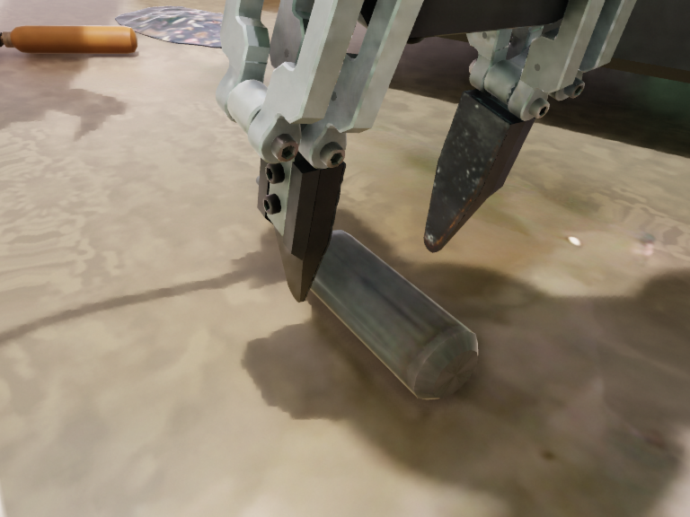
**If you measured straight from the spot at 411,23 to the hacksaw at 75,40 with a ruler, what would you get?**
Approximately 45.7 cm.

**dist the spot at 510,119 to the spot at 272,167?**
Approximately 7.5 cm.

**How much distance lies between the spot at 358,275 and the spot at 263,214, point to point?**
Approximately 5.1 cm.

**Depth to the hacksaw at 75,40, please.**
Approximately 44.5 cm.

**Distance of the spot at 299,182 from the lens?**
Approximately 11.9 cm.

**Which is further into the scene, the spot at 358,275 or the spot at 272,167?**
The spot at 358,275.

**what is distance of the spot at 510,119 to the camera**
Approximately 15.2 cm.

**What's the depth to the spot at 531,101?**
Approximately 14.6 cm.

